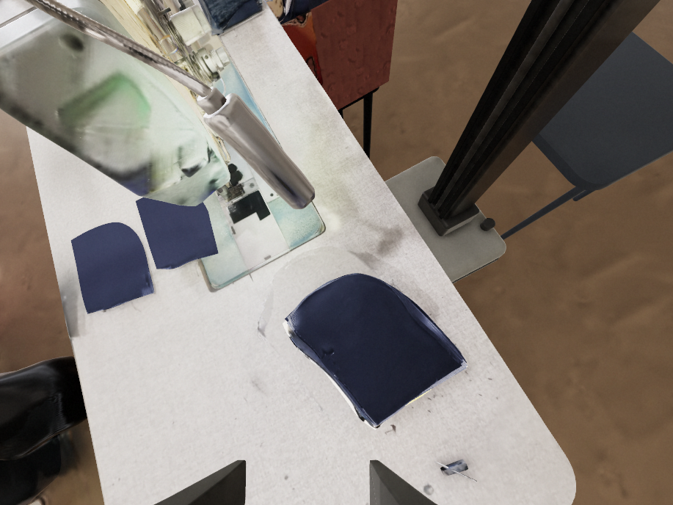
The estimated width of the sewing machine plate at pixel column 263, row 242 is 64 mm.
